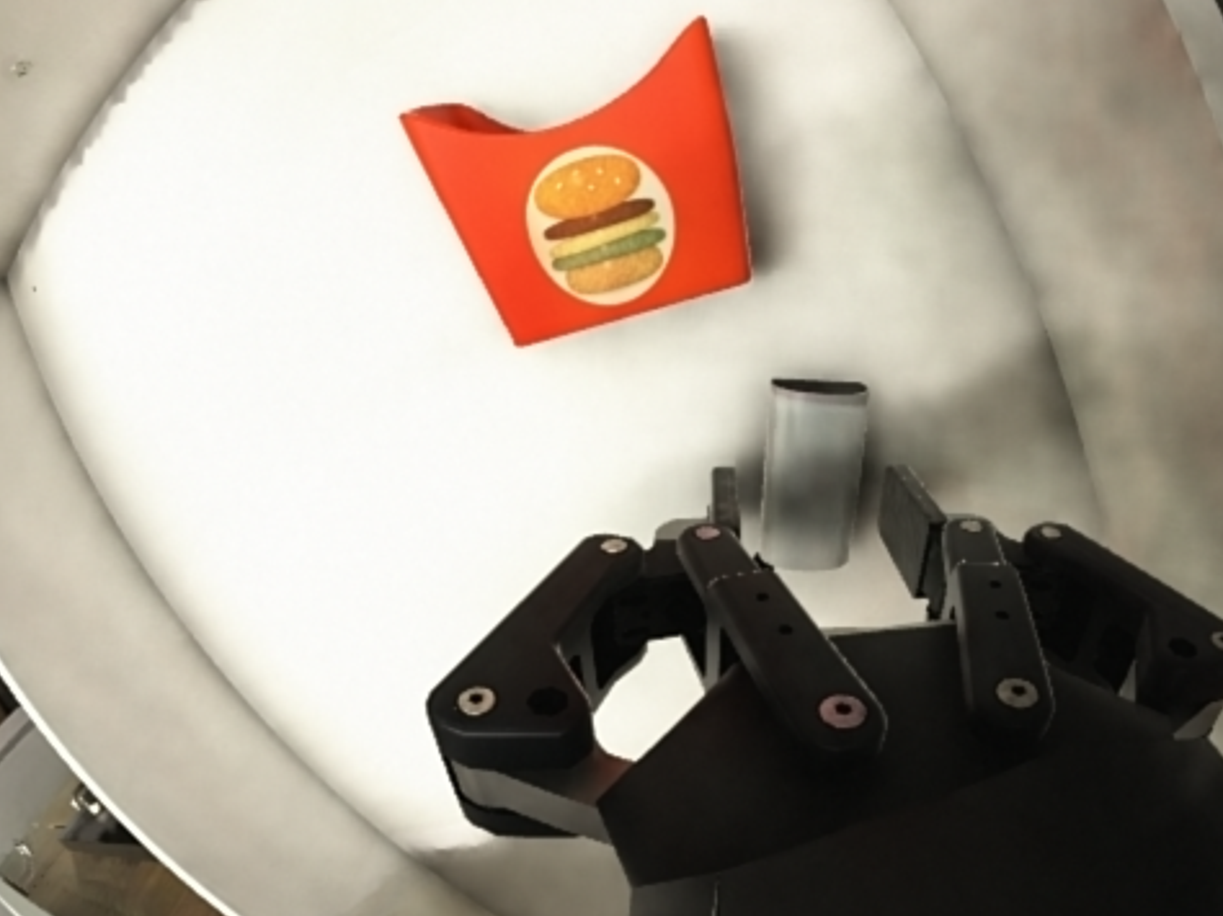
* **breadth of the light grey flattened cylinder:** 3 cm
